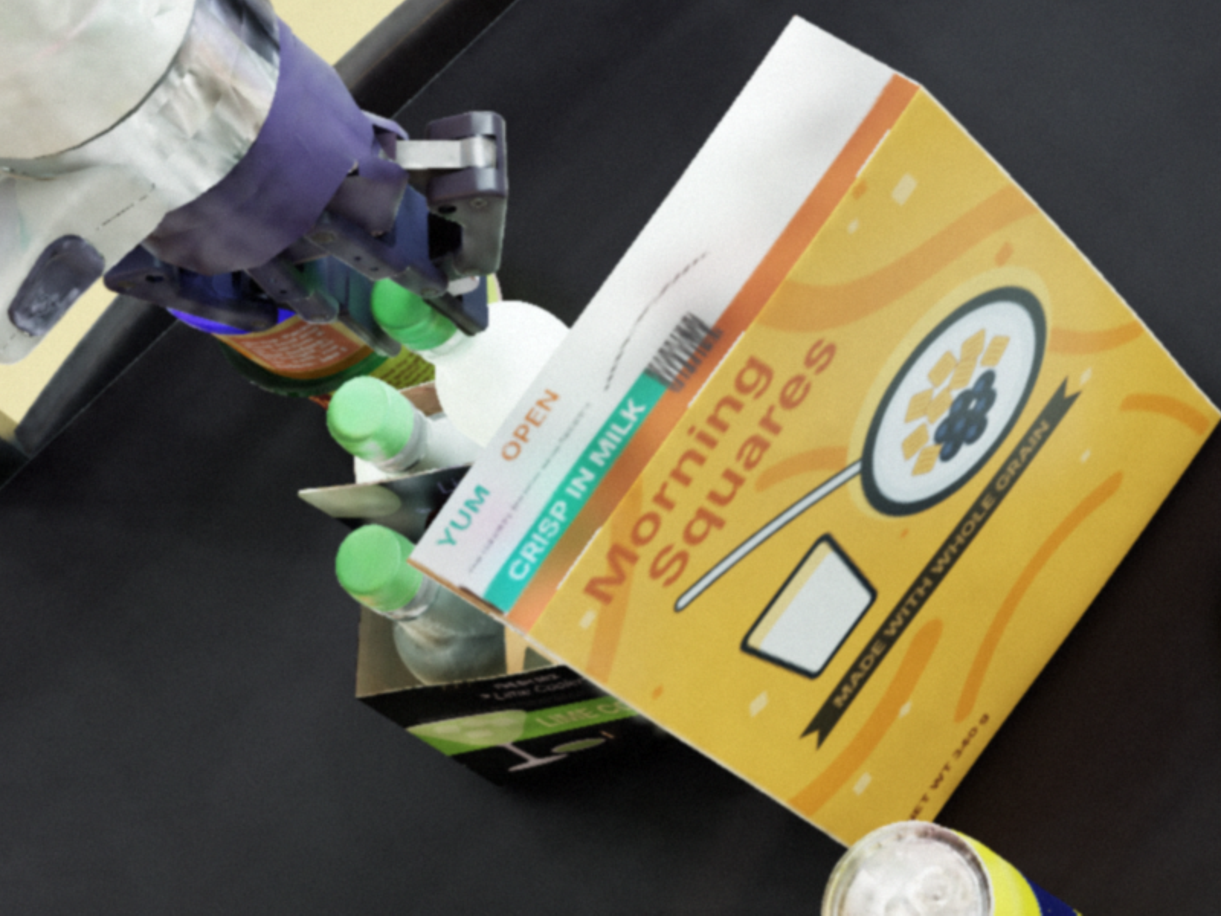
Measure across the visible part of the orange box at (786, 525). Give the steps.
Real size ~ 19.3 cm
Opposite edges: (648, 719), (1025, 193)
Size in pixels = sqrt((1025 - 648)**2 + (719 - 193)**2) = 647 px
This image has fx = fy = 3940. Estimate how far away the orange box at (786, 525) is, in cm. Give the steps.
Distance = focal length * real size / size in pixels = 3940 * 19.3 / 647 = 117.5 cm
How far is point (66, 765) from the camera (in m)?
1.526
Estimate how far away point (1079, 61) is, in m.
1.428
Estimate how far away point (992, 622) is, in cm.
130.5
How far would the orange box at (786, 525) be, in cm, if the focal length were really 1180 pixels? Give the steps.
Distance = focal length * real size / size in pixels = 1180 * 19.3 / 647 = 35.2 cm
